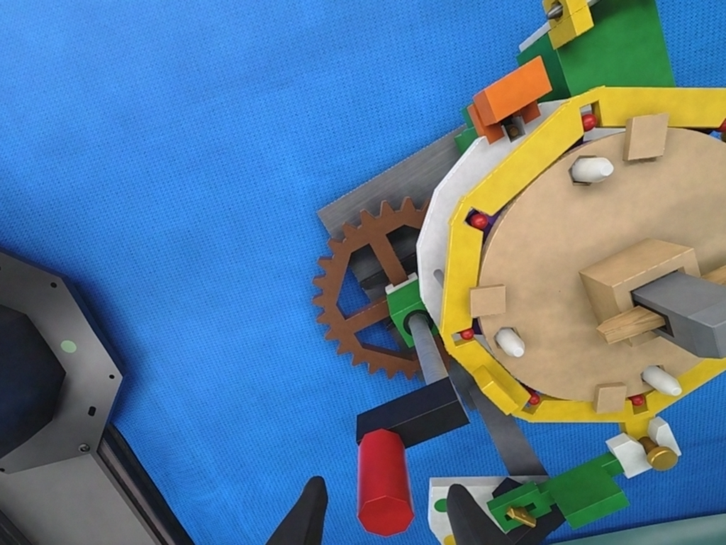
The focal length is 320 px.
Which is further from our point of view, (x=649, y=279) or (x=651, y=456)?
(x=651, y=456)

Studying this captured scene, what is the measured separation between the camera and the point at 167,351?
0.874ft

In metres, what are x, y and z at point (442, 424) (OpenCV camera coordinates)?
(0.029, 0.055, 0.117)

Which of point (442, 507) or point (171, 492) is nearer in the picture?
point (442, 507)

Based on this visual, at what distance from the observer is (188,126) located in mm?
214

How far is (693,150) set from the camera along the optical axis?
11.4cm

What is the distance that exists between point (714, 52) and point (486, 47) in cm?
14.5

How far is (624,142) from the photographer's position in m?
0.112

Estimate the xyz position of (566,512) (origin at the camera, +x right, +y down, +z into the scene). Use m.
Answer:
(0.094, 0.111, 0.147)

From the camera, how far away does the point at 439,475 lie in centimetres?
31.0

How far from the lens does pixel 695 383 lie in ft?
0.476

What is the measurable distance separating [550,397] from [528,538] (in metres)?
0.092

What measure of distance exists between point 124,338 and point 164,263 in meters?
0.078

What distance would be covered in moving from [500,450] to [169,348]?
263 millimetres

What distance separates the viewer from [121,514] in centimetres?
32.6

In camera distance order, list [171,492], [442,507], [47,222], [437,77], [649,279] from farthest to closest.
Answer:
[171,492] → [47,222] → [437,77] → [442,507] → [649,279]

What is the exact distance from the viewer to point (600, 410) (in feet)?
0.474
